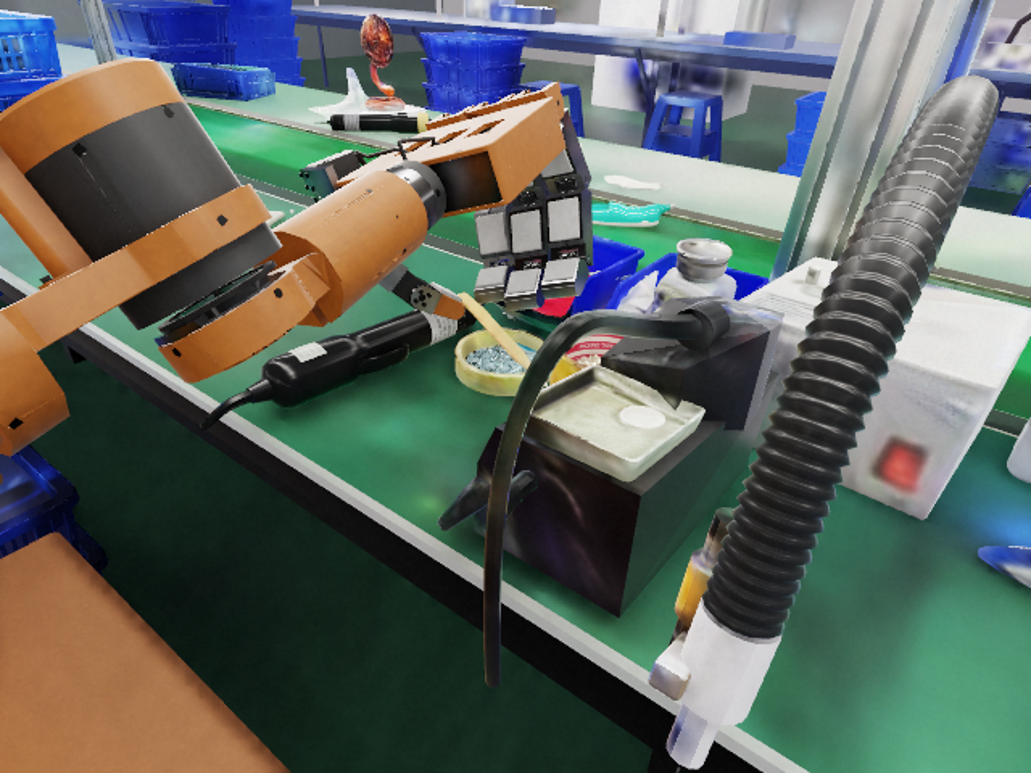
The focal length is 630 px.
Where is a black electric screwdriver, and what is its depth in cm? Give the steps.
Pixel: (313, 359)
Endpoints: (323, 338), (344, 386)
Size in the image = √((344 - 323)² + (386 - 338)²) = 52 px
Physical size ≈ 4.0 cm
Depth = focal length · physical size / size in the image = 630 · 4.0 / 52 = 48.5 cm
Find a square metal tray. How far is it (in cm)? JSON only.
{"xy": [592, 429], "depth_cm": 31.8}
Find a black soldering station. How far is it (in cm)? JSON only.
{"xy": [558, 530], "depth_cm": 33.2}
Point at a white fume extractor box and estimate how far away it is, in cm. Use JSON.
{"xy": [931, 382], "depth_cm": 36.4}
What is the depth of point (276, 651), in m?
1.123
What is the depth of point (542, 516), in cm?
33.5
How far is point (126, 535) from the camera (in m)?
1.339
